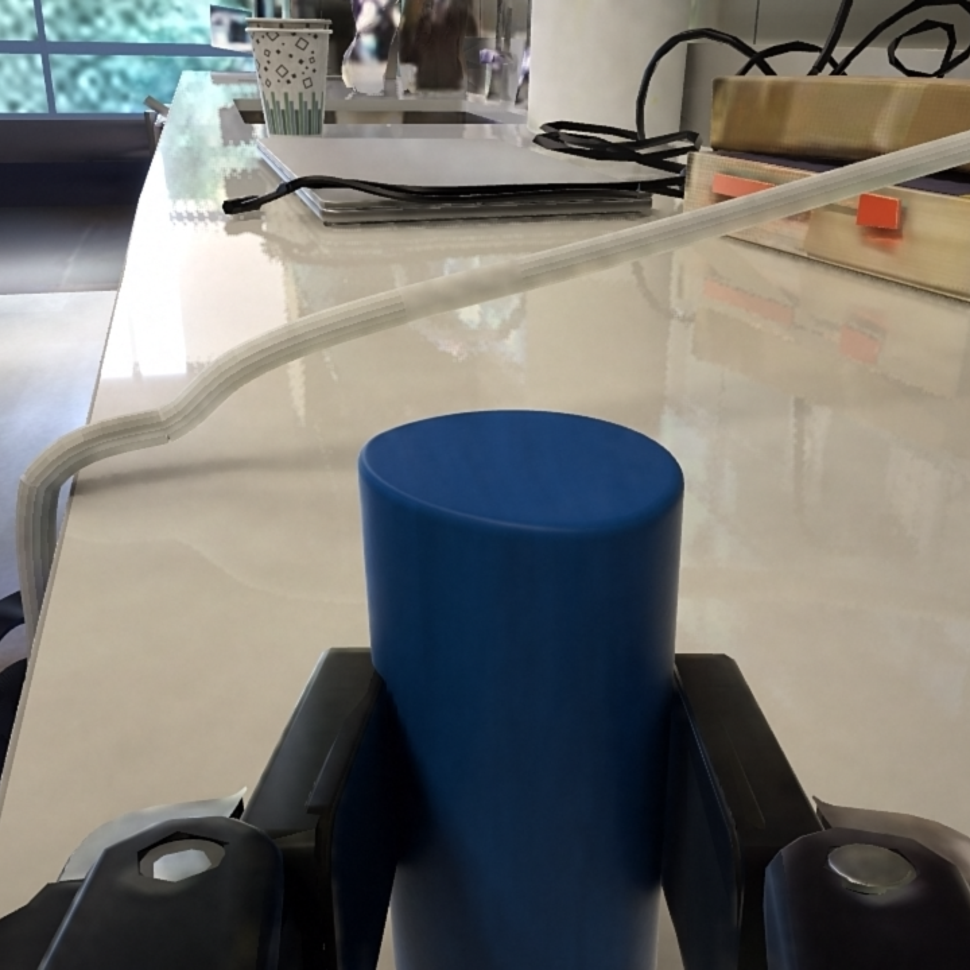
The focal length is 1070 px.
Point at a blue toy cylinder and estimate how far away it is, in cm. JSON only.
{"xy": [540, 796], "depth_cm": 9.0}
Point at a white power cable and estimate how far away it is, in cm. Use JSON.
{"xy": [918, 158], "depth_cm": 33.4}
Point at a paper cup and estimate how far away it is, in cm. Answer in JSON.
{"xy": [290, 57], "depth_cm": 111.4}
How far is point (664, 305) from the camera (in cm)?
48.8
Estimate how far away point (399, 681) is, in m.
0.09
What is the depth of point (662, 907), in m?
0.15
